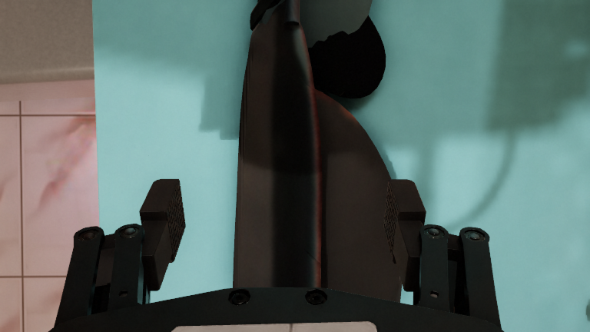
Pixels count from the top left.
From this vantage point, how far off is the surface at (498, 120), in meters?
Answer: 0.209 m
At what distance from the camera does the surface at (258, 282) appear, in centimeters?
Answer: 18.4 cm
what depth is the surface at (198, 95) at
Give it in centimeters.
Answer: 20.6 cm
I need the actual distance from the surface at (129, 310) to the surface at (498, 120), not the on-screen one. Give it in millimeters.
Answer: 169 mm
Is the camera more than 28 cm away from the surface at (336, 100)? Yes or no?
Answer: No
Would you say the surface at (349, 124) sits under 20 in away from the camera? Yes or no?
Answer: Yes
